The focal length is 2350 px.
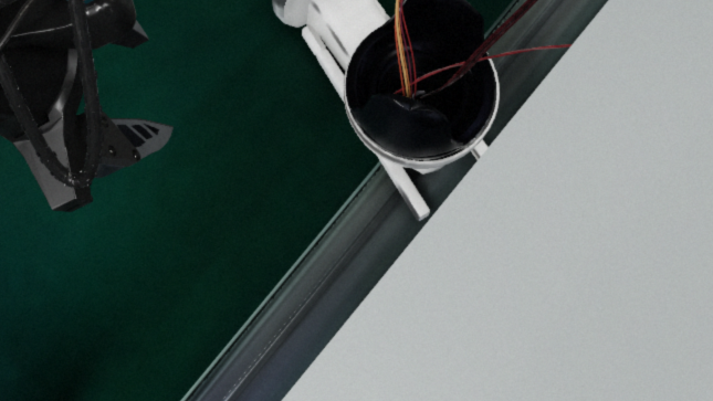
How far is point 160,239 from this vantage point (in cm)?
138.5

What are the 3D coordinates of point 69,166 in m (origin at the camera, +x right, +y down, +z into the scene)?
(-0.138, -0.016, 1.129)

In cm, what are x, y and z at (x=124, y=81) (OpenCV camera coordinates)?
(-13.9, -7.2, 141.2)

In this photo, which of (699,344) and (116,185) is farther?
(116,185)

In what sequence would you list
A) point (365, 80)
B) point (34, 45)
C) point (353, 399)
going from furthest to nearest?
point (365, 80), point (34, 45), point (353, 399)

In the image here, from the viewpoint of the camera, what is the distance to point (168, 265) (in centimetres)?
138.0

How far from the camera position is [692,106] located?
29.35 inches

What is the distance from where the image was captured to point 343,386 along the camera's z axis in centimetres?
71.2

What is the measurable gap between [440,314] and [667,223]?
3.06 inches

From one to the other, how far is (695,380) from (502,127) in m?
0.706

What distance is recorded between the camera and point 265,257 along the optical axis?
4.546ft

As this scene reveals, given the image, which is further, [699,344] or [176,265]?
[176,265]

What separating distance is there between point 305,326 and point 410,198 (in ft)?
0.322

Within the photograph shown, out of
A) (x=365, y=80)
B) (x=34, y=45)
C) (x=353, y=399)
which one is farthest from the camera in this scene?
(x=365, y=80)

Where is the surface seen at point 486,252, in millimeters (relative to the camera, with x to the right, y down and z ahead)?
(40, 16, 727)

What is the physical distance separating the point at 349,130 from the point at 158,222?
12.8 cm

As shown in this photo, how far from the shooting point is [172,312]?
137.2 cm

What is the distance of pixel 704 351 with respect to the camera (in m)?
0.722

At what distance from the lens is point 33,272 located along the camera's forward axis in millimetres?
1374

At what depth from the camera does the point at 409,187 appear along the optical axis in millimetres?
1391

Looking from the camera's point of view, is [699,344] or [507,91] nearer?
[699,344]

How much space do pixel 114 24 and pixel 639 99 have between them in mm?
405

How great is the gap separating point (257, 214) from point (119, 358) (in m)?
0.118
